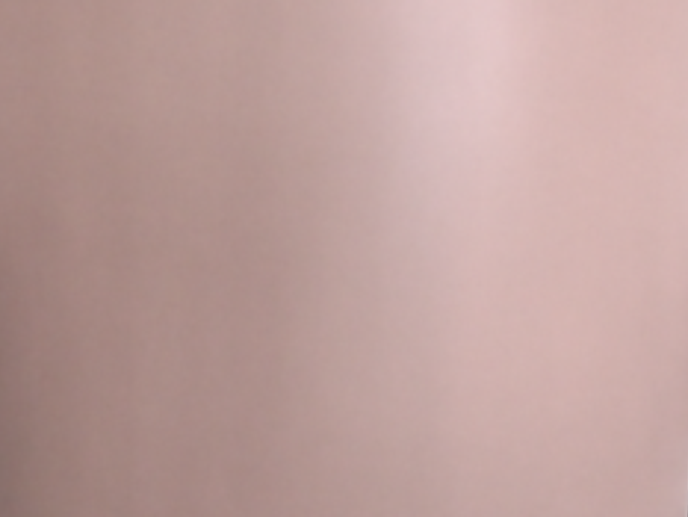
What's the depth of pixel (x=668, y=54) in this frame? Round it.
Answer:
5 cm
What's the depth of pixel (x=175, y=290) in this frame? Round it.
Answer:
4 cm
What's the depth of pixel (x=178, y=202) in this frame? Round it.
Answer:
4 cm
What's the depth of pixel (x=639, y=459) in this frame? Round it.
Answer:
5 cm
What's the depth of pixel (x=379, y=22) in this frame? Round it.
Answer:
4 cm
What's the depth of pixel (x=562, y=158) in this frame? Round it.
Answer:
4 cm
depth from camera for pixel (x=193, y=418)
Round it.
Answer:
4 cm
Give me the direct distance from pixel (x=193, y=418) to pixel (x=379, y=22). Round it.
Answer:
2 cm
